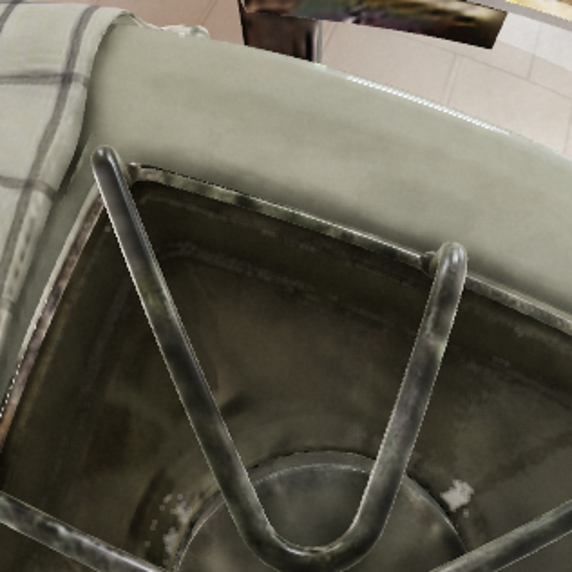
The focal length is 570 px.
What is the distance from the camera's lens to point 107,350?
189 mm

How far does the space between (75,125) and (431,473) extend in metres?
0.162

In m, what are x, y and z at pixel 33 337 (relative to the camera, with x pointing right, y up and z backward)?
(-0.078, -0.013, -0.165)

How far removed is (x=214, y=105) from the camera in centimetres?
17.8

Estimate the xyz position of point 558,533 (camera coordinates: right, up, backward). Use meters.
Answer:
(0.065, -0.055, -0.115)

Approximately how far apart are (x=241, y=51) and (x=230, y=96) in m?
0.019

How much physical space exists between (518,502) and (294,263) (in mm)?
109

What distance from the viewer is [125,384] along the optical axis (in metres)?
0.186

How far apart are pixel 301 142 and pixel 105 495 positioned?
130mm

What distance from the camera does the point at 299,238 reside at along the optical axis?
0.577 feet

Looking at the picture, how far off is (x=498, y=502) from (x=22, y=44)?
23.1 centimetres

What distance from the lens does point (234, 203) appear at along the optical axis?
17.7 centimetres

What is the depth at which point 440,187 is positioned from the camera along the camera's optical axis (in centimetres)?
16.9

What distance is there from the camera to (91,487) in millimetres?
176

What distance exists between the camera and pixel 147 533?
169mm

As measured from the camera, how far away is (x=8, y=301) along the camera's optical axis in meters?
0.165

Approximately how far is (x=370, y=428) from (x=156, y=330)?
79mm

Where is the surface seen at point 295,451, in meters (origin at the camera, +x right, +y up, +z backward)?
(0.003, -0.050, -0.169)
